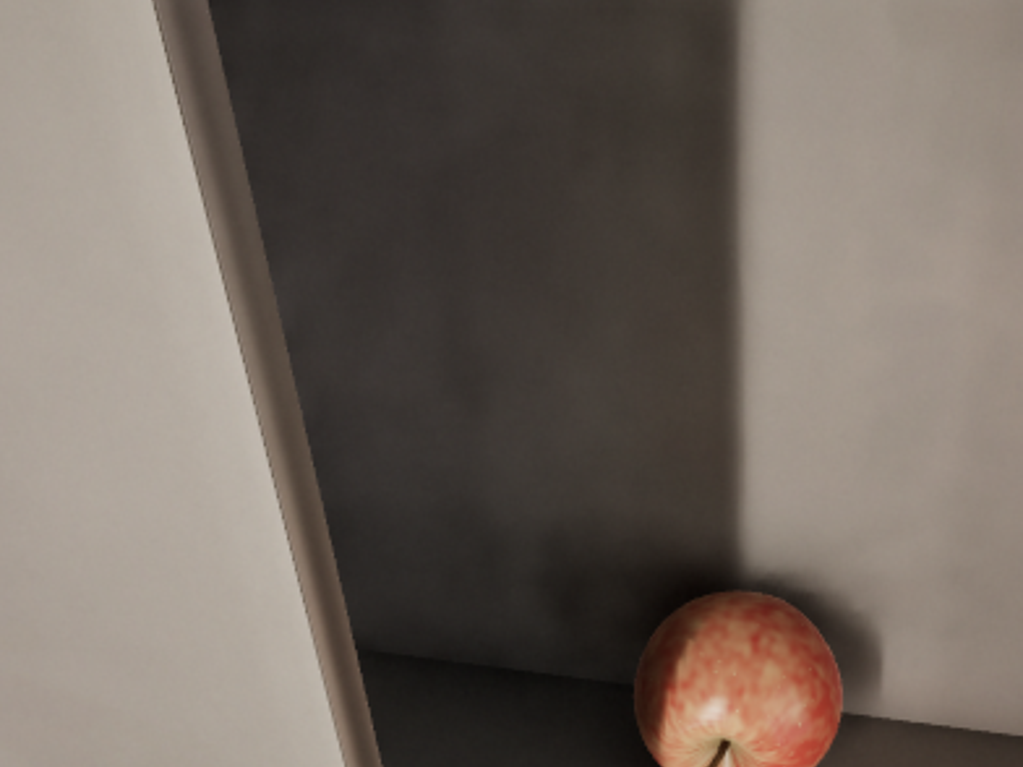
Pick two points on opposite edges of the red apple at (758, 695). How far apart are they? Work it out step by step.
True size ≈ 7.9 cm
Edges: (634, 695), (842, 695)
Size in the image = 842 − 634 = 208 px
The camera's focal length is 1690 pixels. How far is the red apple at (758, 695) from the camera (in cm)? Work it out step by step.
Depth = focal length × true size / size in the image = 1690 × 7.9 / 208 = 64.2 cm
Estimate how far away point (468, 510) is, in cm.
68.0
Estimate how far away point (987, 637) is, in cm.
66.5
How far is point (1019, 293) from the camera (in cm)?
55.6
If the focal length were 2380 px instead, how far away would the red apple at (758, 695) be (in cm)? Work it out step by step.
Depth = focal length × true size / size in the image = 2380 × 7.9 / 208 = 90.4 cm
